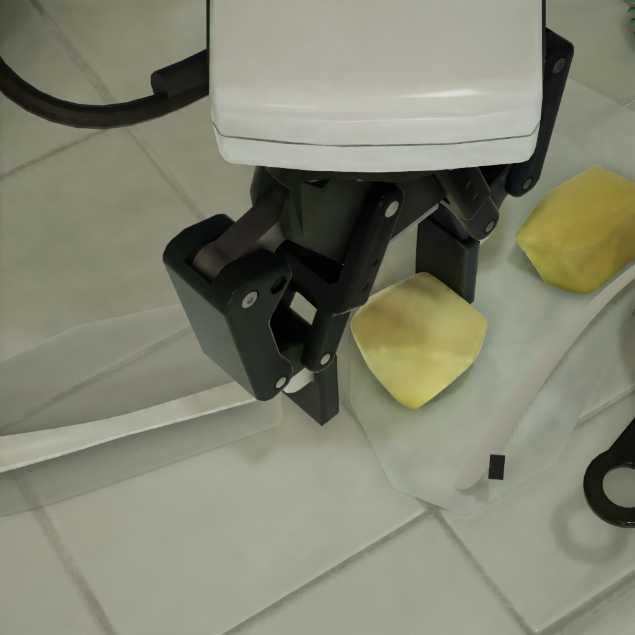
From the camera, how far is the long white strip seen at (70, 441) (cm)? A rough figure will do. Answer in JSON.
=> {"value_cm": 46}
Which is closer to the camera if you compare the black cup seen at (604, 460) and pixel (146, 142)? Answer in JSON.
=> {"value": "black cup seen at (604, 460)"}
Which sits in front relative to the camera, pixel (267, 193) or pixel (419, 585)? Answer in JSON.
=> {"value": "pixel (267, 193)"}
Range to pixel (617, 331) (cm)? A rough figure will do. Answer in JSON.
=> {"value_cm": 48}
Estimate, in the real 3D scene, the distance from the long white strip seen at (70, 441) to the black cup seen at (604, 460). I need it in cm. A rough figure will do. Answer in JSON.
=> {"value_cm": 18}
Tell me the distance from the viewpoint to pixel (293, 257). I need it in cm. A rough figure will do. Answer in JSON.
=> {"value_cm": 39}
